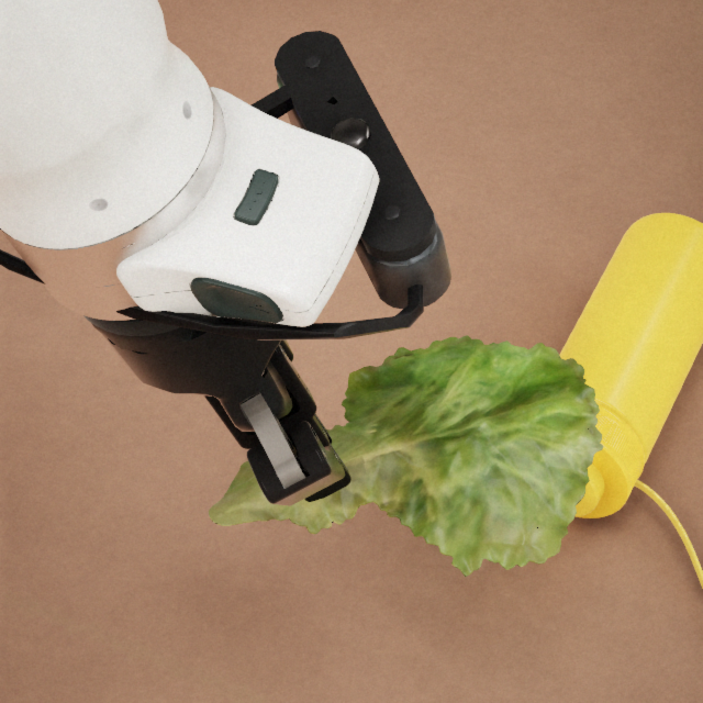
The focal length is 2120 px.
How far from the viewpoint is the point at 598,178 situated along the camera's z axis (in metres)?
1.20

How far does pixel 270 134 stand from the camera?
72.9 centimetres

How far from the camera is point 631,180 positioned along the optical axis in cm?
119.9

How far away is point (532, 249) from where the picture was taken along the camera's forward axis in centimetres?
115.9

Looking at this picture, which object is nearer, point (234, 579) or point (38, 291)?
point (234, 579)

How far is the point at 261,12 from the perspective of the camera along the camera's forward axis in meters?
1.29

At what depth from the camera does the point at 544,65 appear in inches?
49.85

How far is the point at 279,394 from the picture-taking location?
31.77 inches

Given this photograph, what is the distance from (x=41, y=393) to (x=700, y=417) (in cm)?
33.6

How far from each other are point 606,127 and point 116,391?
340 mm

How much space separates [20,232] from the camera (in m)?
0.71

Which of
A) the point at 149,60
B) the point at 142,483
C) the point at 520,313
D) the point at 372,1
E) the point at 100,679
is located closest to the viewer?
the point at 149,60

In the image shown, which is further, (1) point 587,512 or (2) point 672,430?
(2) point 672,430

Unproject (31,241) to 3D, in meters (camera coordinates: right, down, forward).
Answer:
(-0.107, -0.037, 0.711)

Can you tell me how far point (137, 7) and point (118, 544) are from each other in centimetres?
40.8

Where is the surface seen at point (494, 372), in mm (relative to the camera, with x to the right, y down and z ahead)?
(63, 9, 936)

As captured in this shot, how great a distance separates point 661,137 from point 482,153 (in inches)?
4.15
